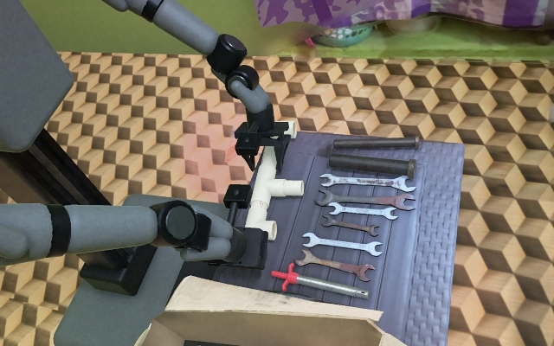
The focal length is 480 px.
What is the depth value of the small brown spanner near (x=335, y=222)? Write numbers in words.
ninety-three centimetres
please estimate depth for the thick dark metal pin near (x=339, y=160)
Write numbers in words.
ninety-nine centimetres
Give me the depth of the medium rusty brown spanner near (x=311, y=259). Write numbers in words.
ninety centimetres
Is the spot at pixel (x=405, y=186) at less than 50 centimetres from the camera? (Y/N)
N
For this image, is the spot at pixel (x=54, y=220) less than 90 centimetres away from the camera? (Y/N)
Y
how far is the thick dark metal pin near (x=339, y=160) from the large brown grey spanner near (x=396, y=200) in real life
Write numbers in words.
fourteen centimetres
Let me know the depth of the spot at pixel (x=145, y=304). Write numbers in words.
one hundred nineteen centimetres
